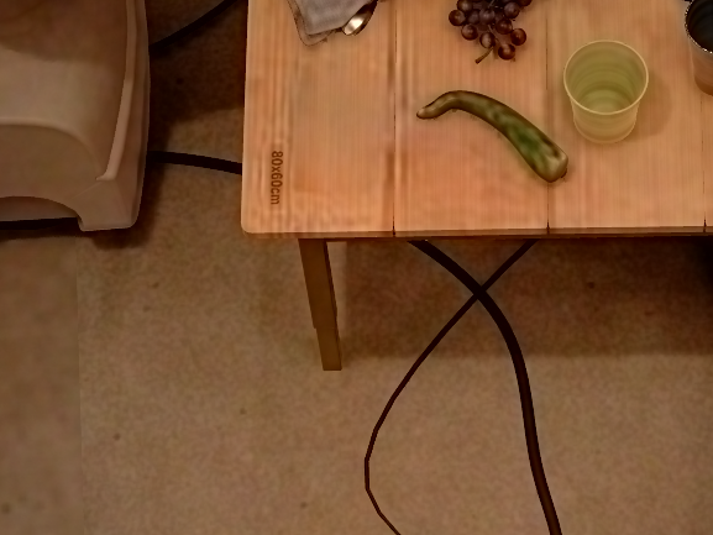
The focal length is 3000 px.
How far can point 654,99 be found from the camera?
2898 millimetres

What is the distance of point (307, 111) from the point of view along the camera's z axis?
2.915 meters

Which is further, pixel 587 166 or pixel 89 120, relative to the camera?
pixel 89 120

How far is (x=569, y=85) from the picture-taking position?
2836 millimetres

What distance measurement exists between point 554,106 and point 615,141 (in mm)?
72

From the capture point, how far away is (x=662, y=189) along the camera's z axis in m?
2.856

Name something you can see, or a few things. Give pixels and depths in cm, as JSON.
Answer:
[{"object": "light green cup", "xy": [614, 101], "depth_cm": 289.5}, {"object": "green curved vegetable", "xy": [481, 105], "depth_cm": 288.1}]

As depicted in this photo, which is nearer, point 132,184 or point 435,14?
point 435,14

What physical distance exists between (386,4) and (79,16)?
36.6 centimetres

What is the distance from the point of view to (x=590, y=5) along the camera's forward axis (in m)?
2.947

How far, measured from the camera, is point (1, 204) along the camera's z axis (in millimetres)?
3280

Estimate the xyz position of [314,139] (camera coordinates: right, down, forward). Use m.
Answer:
(-0.041, -0.124, 2.901)

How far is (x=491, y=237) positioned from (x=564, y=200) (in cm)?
14.6

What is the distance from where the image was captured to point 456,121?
2.900m

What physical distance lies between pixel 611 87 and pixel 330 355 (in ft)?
1.706

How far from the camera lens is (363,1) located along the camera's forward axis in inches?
115.97

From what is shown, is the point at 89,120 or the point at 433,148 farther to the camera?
the point at 89,120

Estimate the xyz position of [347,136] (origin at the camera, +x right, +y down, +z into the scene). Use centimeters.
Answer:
(-0.8, -12.7, 290.0)
